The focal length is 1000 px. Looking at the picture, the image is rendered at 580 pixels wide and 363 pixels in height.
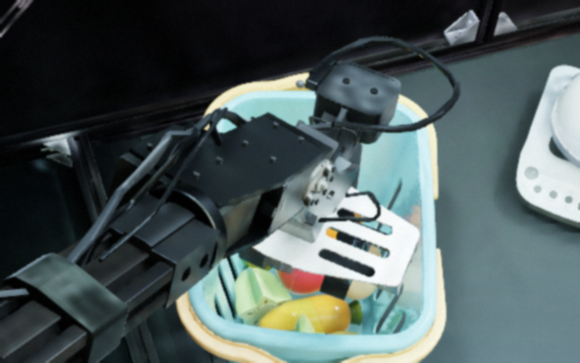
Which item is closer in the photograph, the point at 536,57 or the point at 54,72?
the point at 54,72

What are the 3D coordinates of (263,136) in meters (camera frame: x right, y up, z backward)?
(-0.014, 0.024, -0.526)

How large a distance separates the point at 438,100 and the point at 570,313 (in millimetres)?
267

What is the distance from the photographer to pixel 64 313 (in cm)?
37.9

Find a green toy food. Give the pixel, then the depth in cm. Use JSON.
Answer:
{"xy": [249, 290], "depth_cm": 82.6}

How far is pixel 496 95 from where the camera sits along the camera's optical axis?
102.9 cm

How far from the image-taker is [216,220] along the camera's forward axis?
455 millimetres

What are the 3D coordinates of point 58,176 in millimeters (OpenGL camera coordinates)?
(-218, 5, -940)

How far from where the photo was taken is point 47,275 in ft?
1.277

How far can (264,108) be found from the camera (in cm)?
83.9

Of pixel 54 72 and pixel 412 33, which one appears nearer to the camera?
pixel 54 72

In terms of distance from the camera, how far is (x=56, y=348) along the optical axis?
1.197 ft

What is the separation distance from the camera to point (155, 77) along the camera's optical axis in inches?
37.53

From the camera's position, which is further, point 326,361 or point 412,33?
point 412,33

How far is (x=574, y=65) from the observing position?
106.3cm

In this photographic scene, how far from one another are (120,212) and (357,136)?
23.9 cm

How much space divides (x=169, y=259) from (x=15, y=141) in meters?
0.563

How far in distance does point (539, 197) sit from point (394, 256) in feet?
1.035
